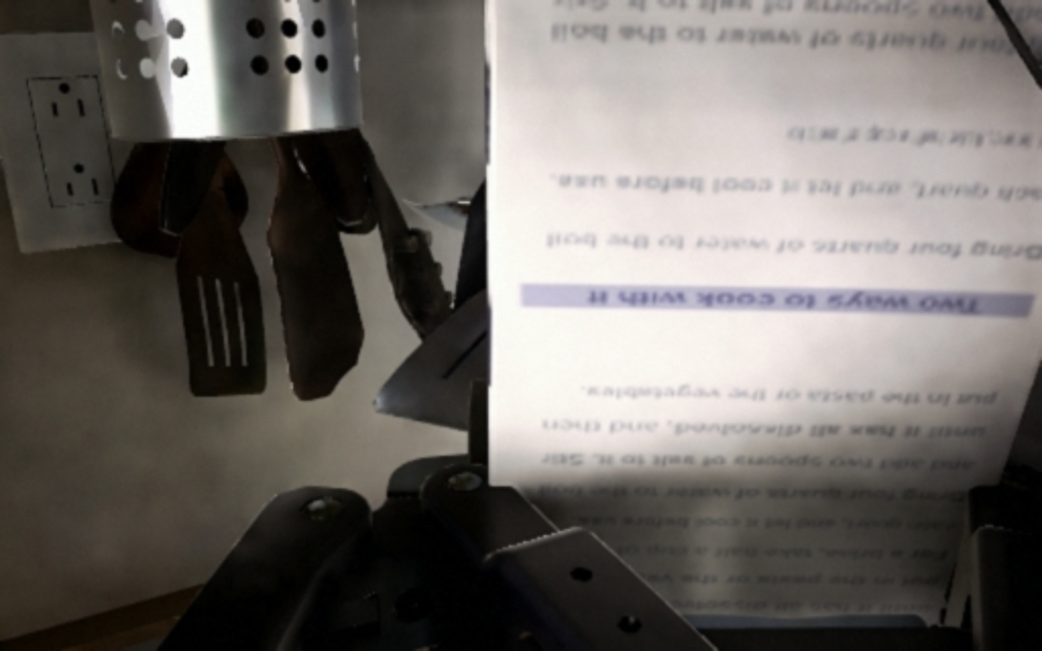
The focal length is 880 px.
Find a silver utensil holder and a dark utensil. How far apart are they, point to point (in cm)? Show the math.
Silver utensil holder: at (222, 45), depth ≈ 36.6 cm
Dark utensil: at (200, 163), depth ≈ 39.2 cm
Gap in the image plane ≈ 4.8 cm
Depth gap = 39.2 - 36.6 = 2.6 cm
Distance = √(gap in the image plane² + depth gap²) = √(4.8² + 2.6²) = 5.5 cm
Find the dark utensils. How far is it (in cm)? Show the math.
Position in the image: (336, 326)
Opposite edges: (293, 146), (332, 392)
Size in the image = √((332 - 293)² + (392 - 146)²) = 249 px
Physical size ≈ 12.2 cm
Distance = focal length × physical size / size in the image = 880 × 12.2 / 249 = 43.1 cm
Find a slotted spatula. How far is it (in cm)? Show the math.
Position in the image: (230, 261)
Opposite edges: (177, 284), (257, 274)
Size in the image = √((257 - 177)² + (284 - 274)²) = 81 px
Physical size ≈ 4.3 cm
Distance = focal length × physical size / size in the image = 880 × 4.3 / 81 = 46.7 cm
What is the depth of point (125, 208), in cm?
46.0
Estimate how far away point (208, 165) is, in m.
0.395
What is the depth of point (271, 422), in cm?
56.8
